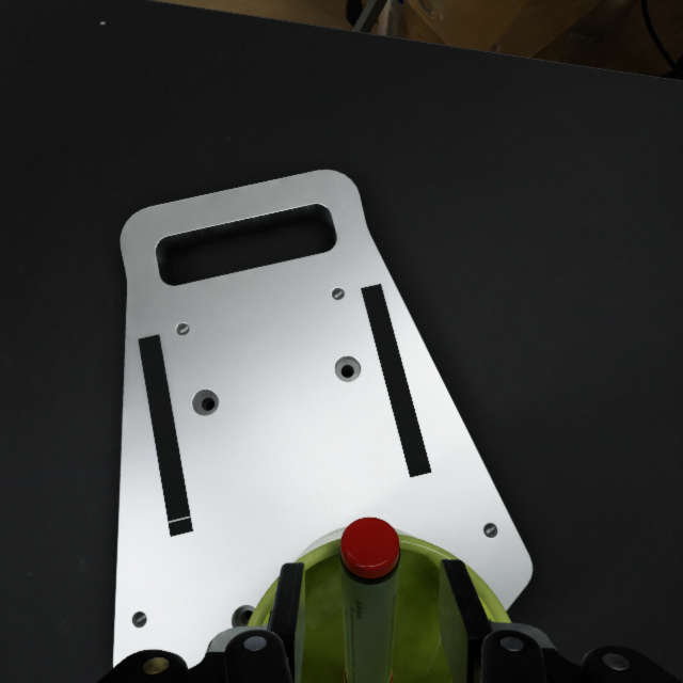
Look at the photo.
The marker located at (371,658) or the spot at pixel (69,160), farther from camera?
spot at pixel (69,160)

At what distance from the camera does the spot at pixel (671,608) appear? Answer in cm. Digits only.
29.0

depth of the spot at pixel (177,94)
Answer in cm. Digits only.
35.9

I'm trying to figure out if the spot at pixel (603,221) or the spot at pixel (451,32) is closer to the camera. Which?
spot at pixel (603,221)

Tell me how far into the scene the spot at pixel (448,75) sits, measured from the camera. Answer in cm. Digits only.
36.2

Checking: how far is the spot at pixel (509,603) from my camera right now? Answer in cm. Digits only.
27.3

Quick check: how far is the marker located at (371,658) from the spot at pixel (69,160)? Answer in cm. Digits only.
30.3

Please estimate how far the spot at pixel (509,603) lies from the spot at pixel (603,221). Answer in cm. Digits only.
20.6

